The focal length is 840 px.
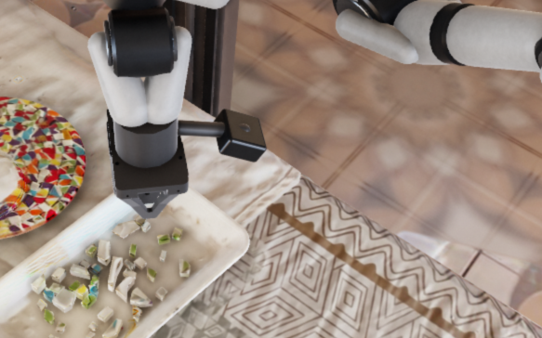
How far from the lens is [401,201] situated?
1.98m

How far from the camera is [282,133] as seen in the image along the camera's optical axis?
81.98 inches

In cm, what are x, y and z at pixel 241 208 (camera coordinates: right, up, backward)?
(-3.3, -4.4, -93.7)

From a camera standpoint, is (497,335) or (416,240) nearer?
(497,335)

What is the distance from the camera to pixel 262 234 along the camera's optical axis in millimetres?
920

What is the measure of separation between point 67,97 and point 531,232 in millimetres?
1293

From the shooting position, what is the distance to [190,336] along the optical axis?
2.736 ft

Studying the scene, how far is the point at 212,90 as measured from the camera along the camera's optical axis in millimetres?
1375

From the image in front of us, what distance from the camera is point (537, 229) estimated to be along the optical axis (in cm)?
196.9

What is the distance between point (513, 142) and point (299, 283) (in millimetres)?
1392

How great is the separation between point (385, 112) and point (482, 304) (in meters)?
1.30

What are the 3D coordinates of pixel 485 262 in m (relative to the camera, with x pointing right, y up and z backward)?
(0.483, -0.210, -1.898)

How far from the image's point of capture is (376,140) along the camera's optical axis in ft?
6.88

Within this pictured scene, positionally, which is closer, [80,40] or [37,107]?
[37,107]

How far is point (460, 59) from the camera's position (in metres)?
0.86

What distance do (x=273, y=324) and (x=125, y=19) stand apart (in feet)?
1.14

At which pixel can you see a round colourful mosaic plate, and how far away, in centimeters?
[20,204], 89.2 centimeters

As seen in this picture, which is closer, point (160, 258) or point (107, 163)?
point (160, 258)
